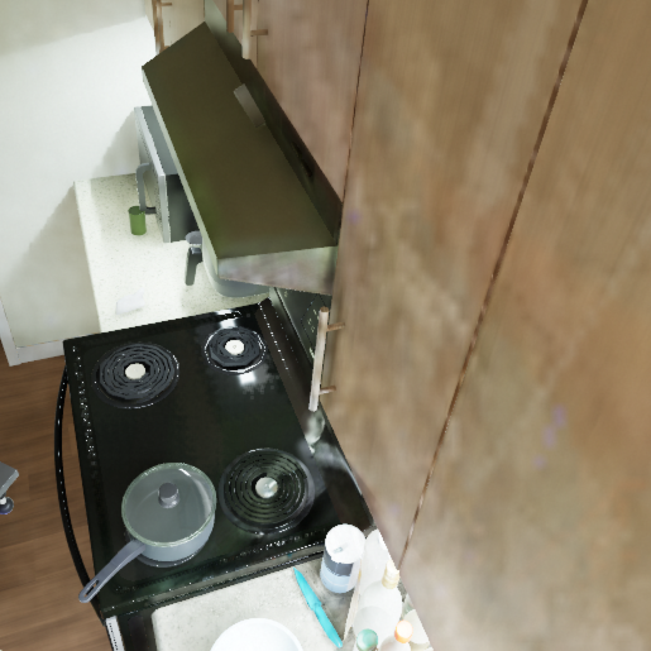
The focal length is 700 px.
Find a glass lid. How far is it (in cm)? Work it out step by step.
Location: (159, 511)
Edge pixels: (121, 504), (216, 504)
Span in pixels = 216 - 121 = 95 px
True span ≈ 19.1 cm
Distance from the camera = focal length * true span / span in pixels = 700 * 19.1 / 95 = 140.7 cm
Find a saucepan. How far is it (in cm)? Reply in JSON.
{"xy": [139, 547], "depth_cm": 138.3}
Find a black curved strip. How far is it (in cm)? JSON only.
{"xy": [73, 551], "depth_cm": 150.8}
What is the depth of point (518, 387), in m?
0.57
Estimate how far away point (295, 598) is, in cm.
147.0
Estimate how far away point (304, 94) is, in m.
0.94
